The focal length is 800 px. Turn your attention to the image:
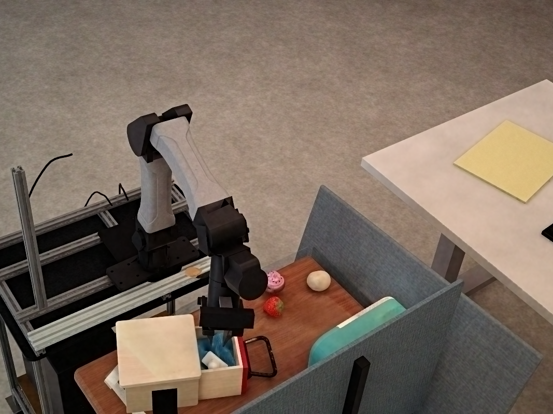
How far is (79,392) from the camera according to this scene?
1.854m

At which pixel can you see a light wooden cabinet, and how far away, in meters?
(154, 382), 1.430 meters

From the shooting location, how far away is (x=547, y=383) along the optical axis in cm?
243.8

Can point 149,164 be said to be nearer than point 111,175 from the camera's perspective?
Yes

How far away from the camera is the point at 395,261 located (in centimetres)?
169.3

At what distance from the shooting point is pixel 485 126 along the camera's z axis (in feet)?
7.157

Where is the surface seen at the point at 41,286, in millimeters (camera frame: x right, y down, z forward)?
(-473, 161, 1616)

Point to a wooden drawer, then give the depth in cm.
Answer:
[228, 380], 150.1 cm

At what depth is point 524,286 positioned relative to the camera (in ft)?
5.689

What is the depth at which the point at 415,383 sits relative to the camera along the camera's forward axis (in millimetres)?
1580

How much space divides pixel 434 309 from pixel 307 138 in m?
1.927

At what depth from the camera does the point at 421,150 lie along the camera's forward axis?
2.074 metres

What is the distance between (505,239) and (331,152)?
1.442 m

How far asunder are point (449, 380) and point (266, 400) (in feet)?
1.863

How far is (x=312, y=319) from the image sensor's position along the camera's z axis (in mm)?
1695

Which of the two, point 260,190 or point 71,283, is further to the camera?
point 260,190

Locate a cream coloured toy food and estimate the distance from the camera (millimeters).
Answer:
(321, 280), 1735 millimeters

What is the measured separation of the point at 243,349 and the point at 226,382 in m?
0.069

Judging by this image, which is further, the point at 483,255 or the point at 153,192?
the point at 483,255

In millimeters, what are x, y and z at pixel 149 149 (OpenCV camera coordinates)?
(-234, -105, 1466)
